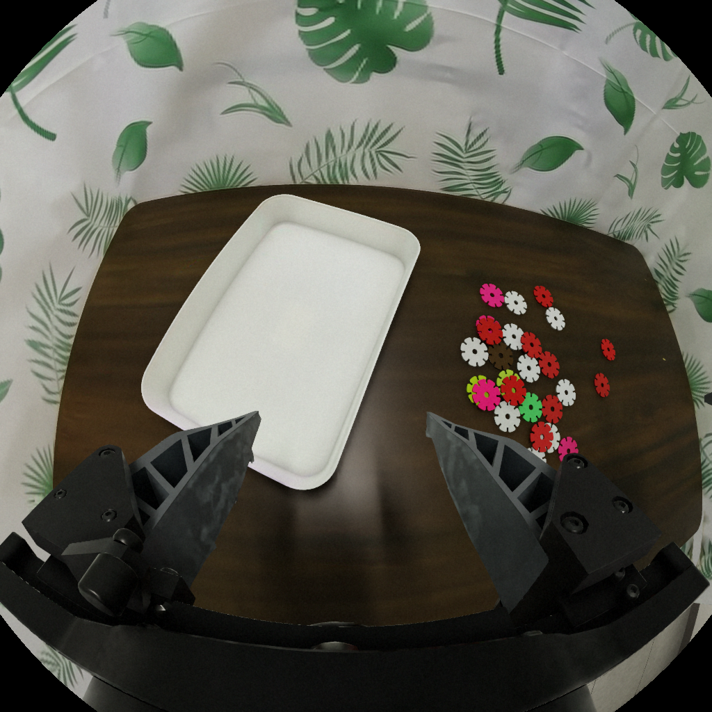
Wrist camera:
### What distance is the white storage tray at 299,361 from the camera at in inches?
10.8 inches.

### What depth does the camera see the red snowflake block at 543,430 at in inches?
10.5 inches.

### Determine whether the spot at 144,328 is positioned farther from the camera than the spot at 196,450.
Yes.

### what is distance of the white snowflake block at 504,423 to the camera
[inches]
10.6 inches.

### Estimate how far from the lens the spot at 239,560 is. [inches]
8.2 inches.

